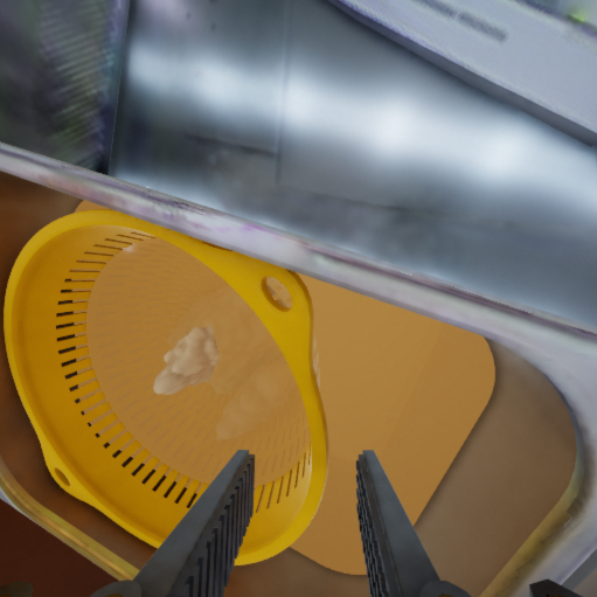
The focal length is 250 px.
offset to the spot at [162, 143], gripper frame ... Left: 15 centimetres, up: 23 centimetres, forward: 11 centimetres
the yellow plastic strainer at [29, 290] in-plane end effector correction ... Left: 18 centimetres, up: 8 centimetres
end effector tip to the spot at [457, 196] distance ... 20 centimetres
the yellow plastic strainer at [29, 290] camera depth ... 16 centimetres
